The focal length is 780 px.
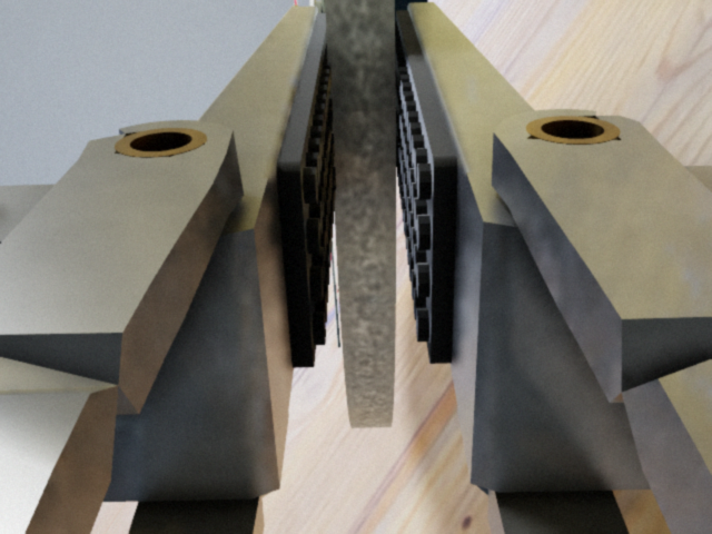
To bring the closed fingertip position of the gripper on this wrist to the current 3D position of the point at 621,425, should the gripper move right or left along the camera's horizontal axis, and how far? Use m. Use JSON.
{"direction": "right", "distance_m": 0.018}

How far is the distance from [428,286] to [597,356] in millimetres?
37

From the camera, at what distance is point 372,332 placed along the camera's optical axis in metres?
0.127

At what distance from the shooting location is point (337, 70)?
0.102 m

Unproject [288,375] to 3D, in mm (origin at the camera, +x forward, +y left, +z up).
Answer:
(68, 6, -10)

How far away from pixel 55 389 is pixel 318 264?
0.045 meters

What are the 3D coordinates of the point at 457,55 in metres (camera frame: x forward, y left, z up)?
(0.092, -0.012, 0.025)

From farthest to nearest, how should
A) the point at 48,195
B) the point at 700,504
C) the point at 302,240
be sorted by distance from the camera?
the point at 302,240
the point at 48,195
the point at 700,504

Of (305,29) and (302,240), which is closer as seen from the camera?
(302,240)

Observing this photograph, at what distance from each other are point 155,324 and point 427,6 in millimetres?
102

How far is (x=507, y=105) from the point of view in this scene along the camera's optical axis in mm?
73

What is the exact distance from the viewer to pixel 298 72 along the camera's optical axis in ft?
0.289

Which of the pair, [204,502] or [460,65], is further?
[460,65]

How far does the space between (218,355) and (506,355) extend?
2.0 centimetres

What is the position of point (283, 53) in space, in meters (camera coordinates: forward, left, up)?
(0.096, 0.009, 0.026)

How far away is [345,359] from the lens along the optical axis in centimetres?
13.3

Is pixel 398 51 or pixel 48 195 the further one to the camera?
pixel 398 51

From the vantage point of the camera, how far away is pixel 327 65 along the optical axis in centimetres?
10.0

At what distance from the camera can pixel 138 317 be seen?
0.032m

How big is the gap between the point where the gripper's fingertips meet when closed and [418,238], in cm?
6.9

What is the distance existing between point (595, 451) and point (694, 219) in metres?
0.025

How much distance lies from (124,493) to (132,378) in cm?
3.1

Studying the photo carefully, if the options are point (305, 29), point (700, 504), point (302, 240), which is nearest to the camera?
point (700, 504)

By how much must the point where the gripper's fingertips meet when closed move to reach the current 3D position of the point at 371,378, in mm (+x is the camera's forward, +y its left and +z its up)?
(9, -1, -52)

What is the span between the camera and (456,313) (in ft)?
0.218

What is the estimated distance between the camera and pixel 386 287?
120mm
